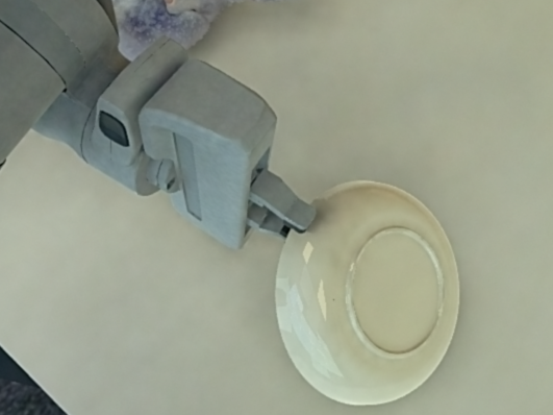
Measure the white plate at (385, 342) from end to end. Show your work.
True size ≈ 16.8 cm
Opposite edges: (367, 181), (367, 404)
Apparent size = 404 - 181 = 223 px
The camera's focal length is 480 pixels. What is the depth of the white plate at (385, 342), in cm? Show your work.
Depth = focal length * true size / apparent size = 480 * 16.8 / 223 = 36.2 cm
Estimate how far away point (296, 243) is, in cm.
35.0
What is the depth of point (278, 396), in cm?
41.0
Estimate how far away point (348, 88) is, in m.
0.569
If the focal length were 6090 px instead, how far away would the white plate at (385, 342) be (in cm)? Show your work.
Depth = focal length * true size / apparent size = 6090 * 16.8 / 223 = 458.8 cm
